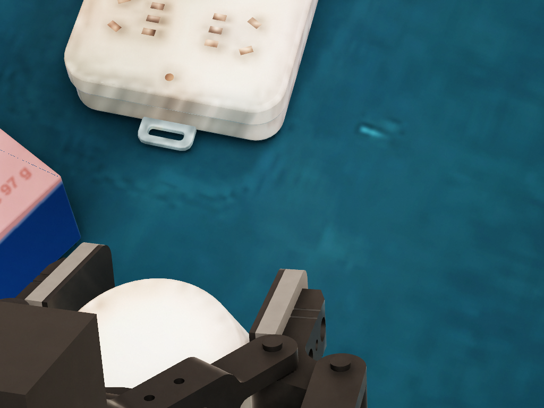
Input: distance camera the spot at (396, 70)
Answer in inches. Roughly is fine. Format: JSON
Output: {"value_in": 25}
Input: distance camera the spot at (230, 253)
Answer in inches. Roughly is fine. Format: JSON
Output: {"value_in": 23}
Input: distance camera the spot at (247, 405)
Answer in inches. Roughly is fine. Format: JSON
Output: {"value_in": 15}
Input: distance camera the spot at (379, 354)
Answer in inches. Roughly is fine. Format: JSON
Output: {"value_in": 22}
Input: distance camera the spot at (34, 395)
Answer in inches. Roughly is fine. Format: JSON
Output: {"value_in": 9}
